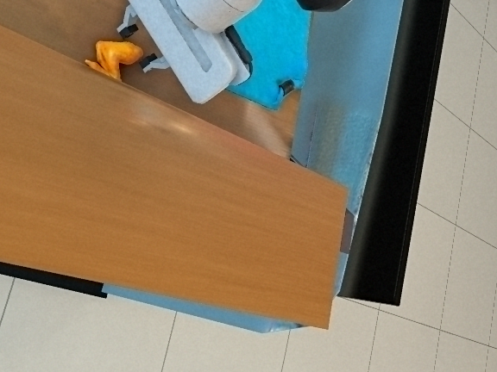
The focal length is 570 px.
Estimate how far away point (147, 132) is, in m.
0.60
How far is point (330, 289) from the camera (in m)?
0.78
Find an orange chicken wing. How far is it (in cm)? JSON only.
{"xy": [124, 52], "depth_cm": 69.9}
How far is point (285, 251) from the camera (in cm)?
72.9
